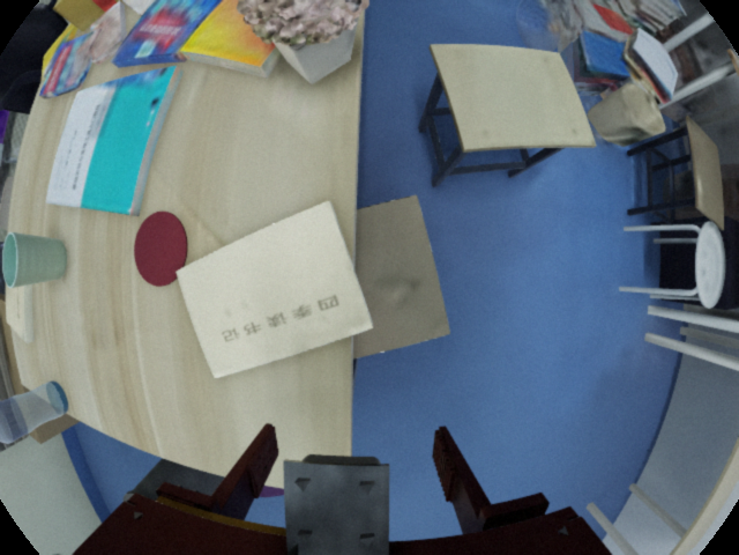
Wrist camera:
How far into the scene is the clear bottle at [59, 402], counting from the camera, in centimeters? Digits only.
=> 28.0
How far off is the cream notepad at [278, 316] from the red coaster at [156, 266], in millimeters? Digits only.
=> 172
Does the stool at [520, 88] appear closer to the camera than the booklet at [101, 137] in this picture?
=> Nope.
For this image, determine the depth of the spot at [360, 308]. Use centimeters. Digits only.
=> 27.5
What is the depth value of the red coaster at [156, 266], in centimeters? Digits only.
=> 28.8
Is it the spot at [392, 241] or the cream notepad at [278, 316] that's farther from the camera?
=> spot at [392, 241]
